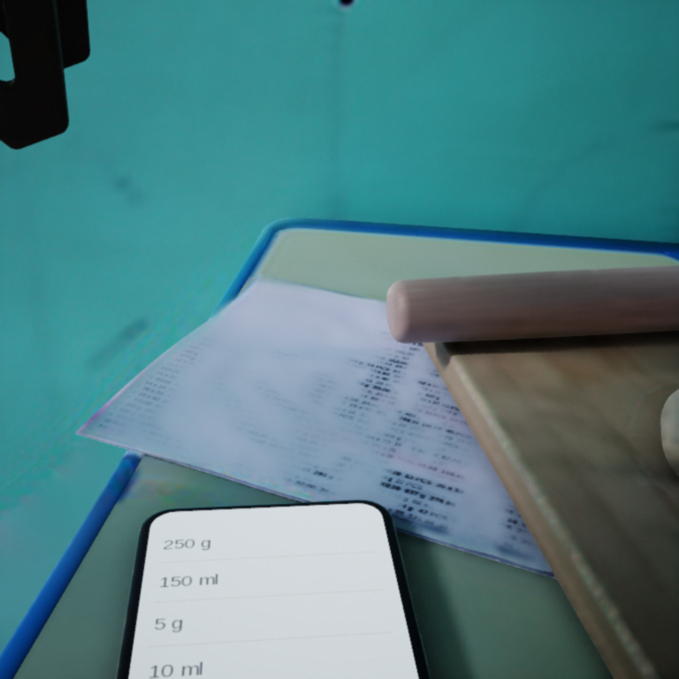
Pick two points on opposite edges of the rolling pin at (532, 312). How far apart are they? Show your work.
Actual size ≈ 2.6 cm
Edges: (531, 272), (534, 337)
Size in pixels = √((534 − 531)² + (337 − 272)²) = 65 px
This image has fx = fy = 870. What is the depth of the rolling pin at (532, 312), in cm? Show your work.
Distance from the camera = focal length × actual size ÷ size in pixels = 870 × 2.6 ÷ 65 = 34.8 cm
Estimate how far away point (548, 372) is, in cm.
32.5
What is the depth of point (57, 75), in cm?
19.5
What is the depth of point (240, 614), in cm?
22.6
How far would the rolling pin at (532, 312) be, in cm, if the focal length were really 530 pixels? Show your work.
Distance from the camera = focal length × actual size ÷ size in pixels = 530 × 2.6 ÷ 65 = 21.2 cm
